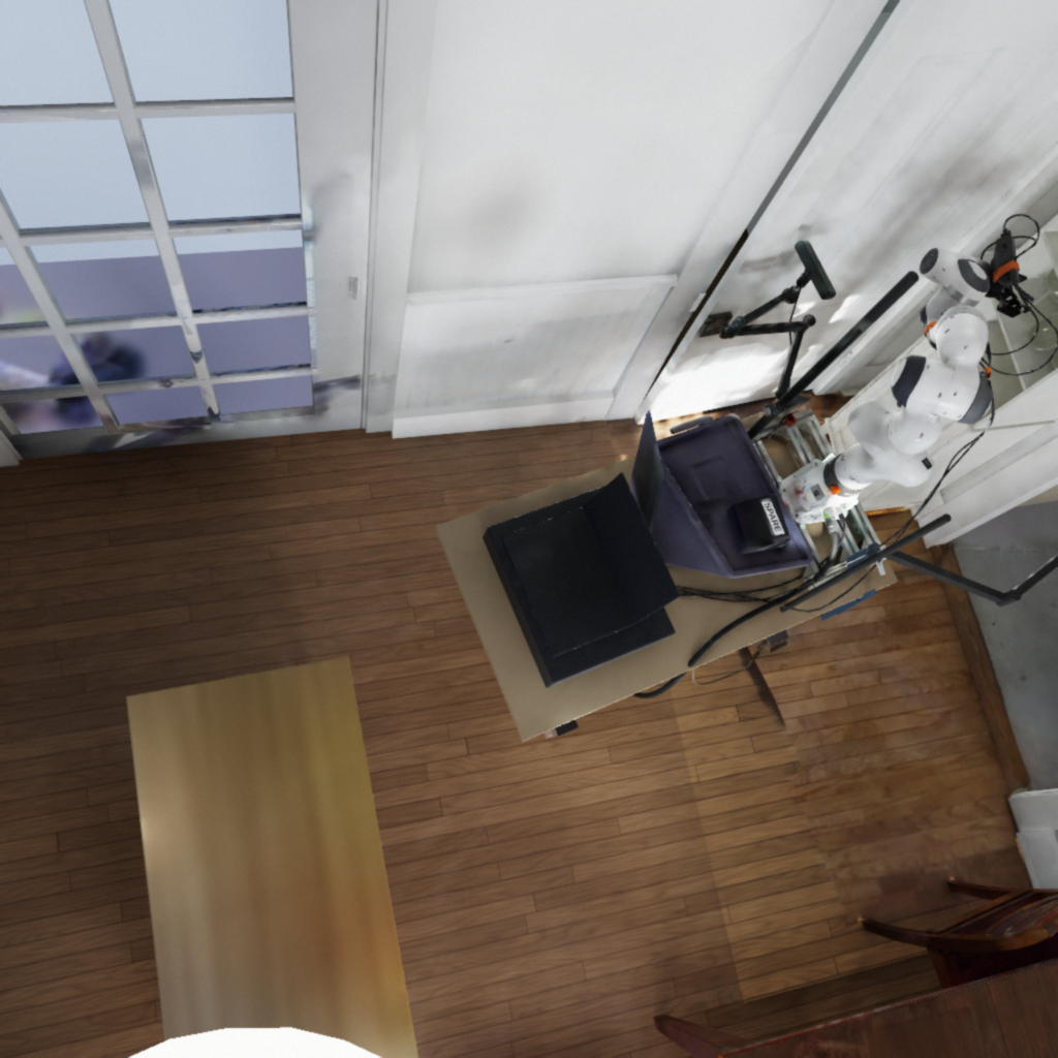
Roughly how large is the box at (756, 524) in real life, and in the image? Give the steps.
True span ≈ 13.7 cm
Edge pixels: (733, 532), (784, 517)
Span in the image = √((784 - 733)² + (532 - 517)²) = 53 px
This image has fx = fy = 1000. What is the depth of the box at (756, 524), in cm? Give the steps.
Depth = focal length · true span / span in the image = 1000 · 13.7 / 53 = 258.5 cm
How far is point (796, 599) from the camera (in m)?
2.703
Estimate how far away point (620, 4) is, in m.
1.910
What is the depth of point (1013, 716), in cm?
371.0
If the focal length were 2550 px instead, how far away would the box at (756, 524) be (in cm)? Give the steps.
Depth = focal length · true span / span in the image = 2550 · 13.7 / 53 = 659.2 cm
